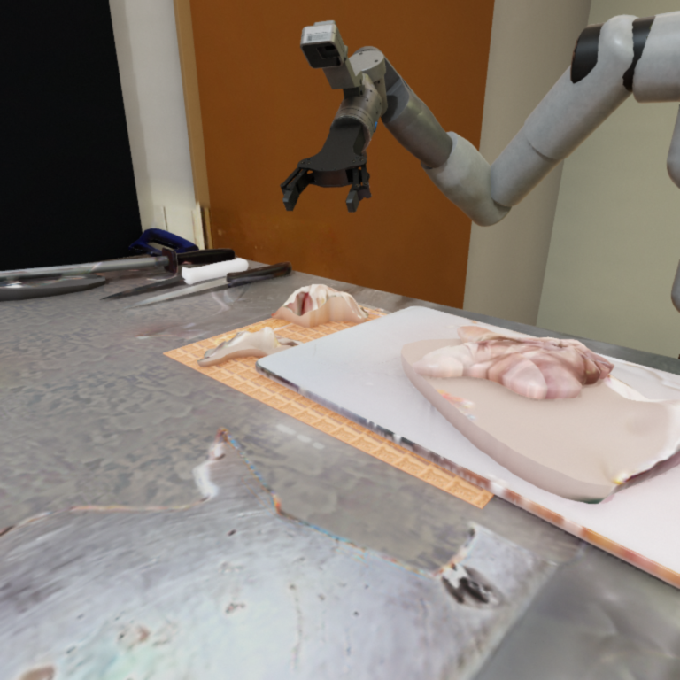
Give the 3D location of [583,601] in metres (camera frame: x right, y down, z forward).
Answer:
(0.125, 0.135, 0.241)

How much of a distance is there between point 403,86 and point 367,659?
744 millimetres

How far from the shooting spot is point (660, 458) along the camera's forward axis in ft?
1.017

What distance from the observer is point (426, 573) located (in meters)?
0.257

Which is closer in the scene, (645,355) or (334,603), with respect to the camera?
(334,603)

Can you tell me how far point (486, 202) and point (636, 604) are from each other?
71.8 cm

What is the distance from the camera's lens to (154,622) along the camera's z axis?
228mm

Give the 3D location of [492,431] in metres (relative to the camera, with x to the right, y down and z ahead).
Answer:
(0.107, 0.064, 0.330)

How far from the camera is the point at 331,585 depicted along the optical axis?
9.80 inches

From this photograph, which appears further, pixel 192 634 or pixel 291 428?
pixel 291 428

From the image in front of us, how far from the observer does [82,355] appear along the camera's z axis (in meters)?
0.530

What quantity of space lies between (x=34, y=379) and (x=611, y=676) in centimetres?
51.5

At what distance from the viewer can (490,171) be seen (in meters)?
0.820

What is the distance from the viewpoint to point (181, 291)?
75.5cm

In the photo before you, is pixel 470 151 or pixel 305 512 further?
pixel 470 151

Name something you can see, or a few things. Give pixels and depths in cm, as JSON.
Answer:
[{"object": "black handled honing steel", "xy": [222, 255], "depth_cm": 95.0}, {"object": "white cutting board", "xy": [637, 526], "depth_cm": 27.6}, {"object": "pale meat slab", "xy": [593, 460], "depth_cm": 30.4}, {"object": "flat orange mat", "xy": [227, 374], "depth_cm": 48.2}]

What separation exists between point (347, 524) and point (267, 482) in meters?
0.067

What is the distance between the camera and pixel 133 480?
328 mm
